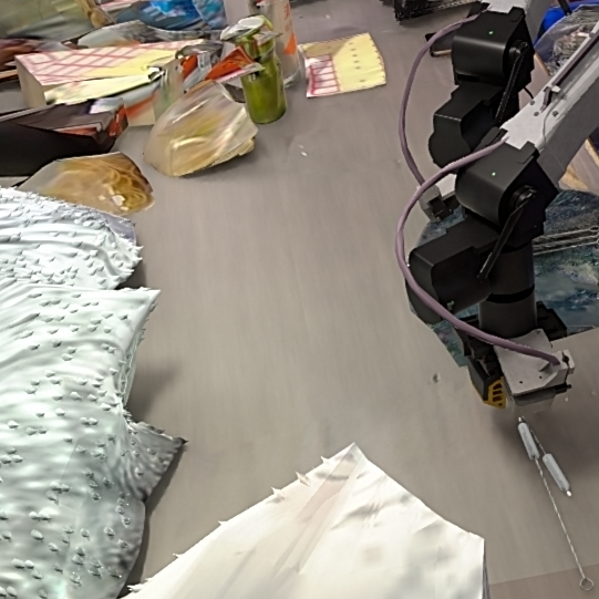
Pixel 392,503 appears at a camera distance of 1.18 metres.
Seen from the camera, the cream plastic bag @ 208,126 lies at a depth of 2.00 metres.
The camera's distance to pixel 119,48 comes out to 2.23 metres.
From the cream plastic bag @ 208,126 to pixel 119,48 it is 0.31 metres.
